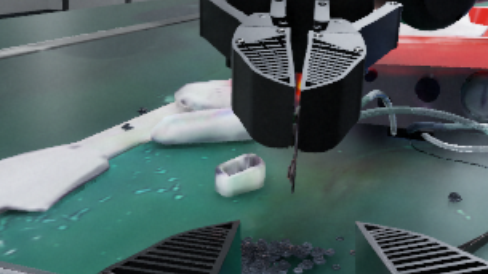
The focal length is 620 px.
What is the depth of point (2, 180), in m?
0.464
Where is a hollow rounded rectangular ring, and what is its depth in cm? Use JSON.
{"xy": [236, 172], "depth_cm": 47.6}
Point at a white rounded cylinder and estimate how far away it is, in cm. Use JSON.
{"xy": [212, 128], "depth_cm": 57.4}
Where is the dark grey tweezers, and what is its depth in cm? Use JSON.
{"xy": [479, 244], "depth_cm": 37.9}
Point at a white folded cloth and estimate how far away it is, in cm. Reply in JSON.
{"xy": [24, 185], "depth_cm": 45.7}
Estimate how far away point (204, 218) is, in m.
0.423
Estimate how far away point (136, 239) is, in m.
0.392
